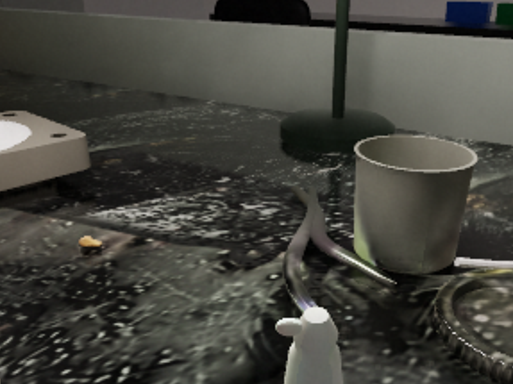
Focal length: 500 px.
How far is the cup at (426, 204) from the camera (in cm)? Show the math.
True size ~ 5.4 cm
Opposite edges: (354, 204), (466, 204)
Size in pixels = 466 - 354 = 112 px
Distance = focal length * true size / size in pixels = 500 * 5.4 / 112 = 24.1 cm
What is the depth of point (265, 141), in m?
0.46
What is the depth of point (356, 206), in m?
0.25
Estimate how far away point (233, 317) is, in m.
0.21
